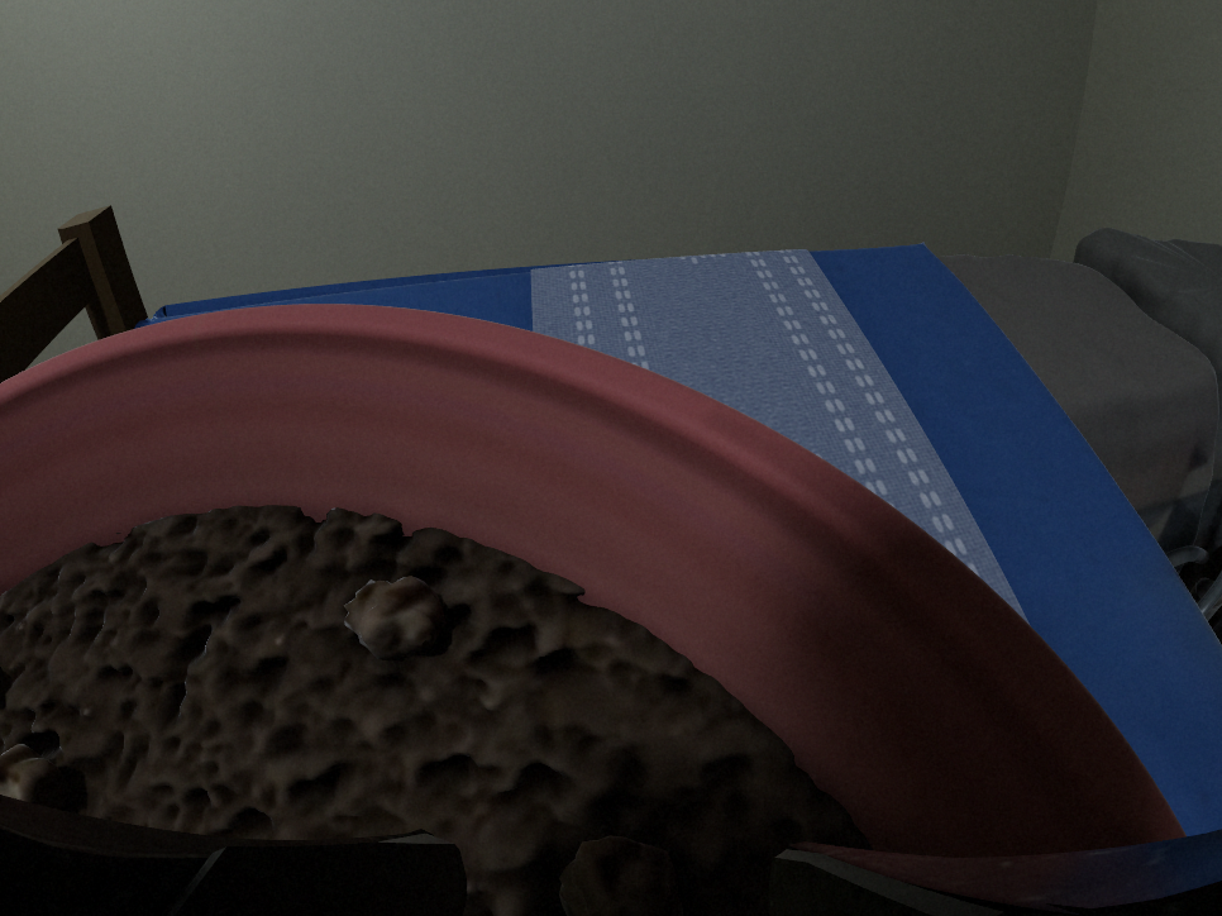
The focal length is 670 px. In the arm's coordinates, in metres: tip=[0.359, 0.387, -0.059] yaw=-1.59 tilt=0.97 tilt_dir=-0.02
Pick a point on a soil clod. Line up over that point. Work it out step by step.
Soil clod: at (624, 901)
Where the gripper would land: (614, 865)
Offset right in the picture ≈ 0.002 m
Offset up in the picture ≈ -0.007 m
Picture right, in the arm's axes = (cos(yaw), sin(yaw)) = (cos(-1.59), sin(-1.59)) = (-0.019, -1.000)
Picture up, in the arm's axes = (-sin(yaw), cos(yaw)) = (1.000, -0.019)
Move = offset right × picture right + offset up × picture up = 0.002 × (-0.019, -1.000) + (-0.007) × (1.000, -0.019) = (-0.007, -0.002) m
Goal = tip + move = (0.359, 0.387) + (-0.007, -0.002) = (0.352, 0.385) m
Distance to move = √((-0.007)² + (-0.002)²) = 0.007 m
Lined up to begin with (within 0.02 m)? 0.007 < 0.02, so yes
